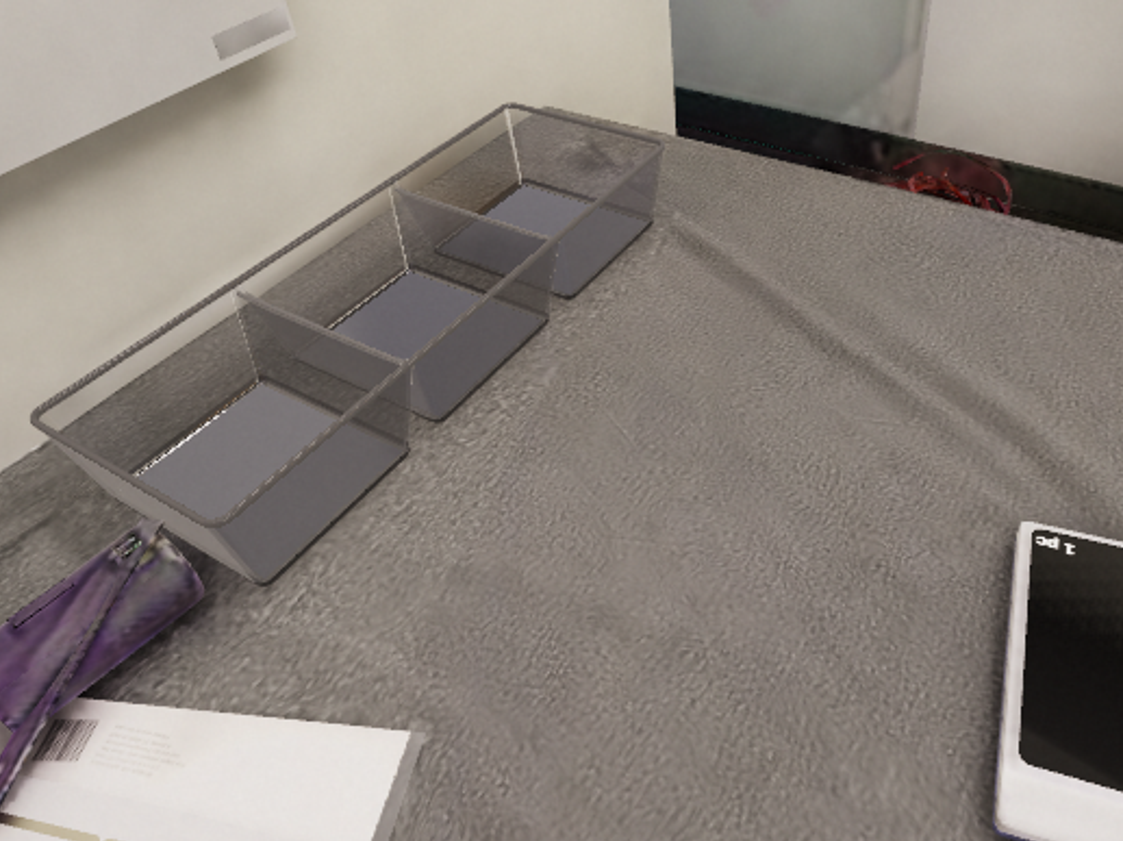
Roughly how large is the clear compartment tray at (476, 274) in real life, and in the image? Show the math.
Physical size ≈ 31.9 cm
Edges: (132, 509), (662, 165)
Size in pixels = √((662 − 132)² + (509 − 165)²) = 632 px
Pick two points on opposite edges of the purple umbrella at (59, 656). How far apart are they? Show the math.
Physical size ≈ 3.8 cm
Edges: (14, 615), (91, 686)
Size in pixels = √((91 − 14)² + (686 − 615)²) = 105 px
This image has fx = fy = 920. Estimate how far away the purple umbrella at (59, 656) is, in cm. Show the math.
Distance = focal length × physical size ÷ size in pixels = 920 × 3.8 ÷ 105 = 33.3 cm
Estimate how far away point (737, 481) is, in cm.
42.0
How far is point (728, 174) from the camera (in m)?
0.630
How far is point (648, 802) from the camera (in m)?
0.312
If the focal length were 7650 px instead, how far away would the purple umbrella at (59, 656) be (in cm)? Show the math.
Distance = focal length × physical size ÷ size in pixels = 7650 × 3.8 ÷ 105 = 276.9 cm
